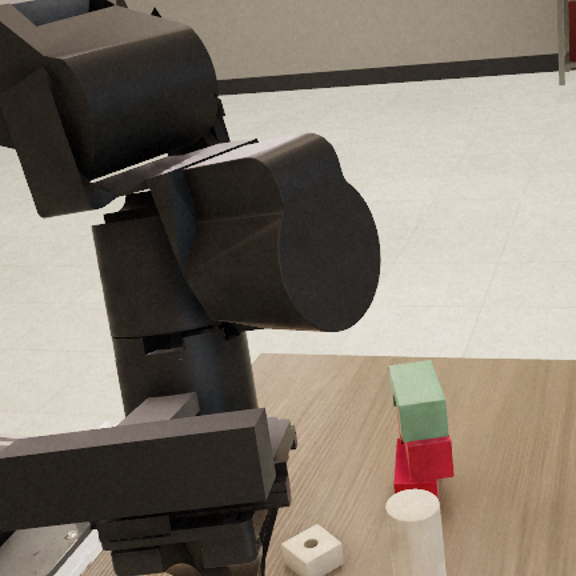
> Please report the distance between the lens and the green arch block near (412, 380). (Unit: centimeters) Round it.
About 62 centimeters
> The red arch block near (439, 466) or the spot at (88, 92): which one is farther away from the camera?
The red arch block near (439, 466)
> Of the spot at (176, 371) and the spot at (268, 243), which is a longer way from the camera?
The spot at (176, 371)
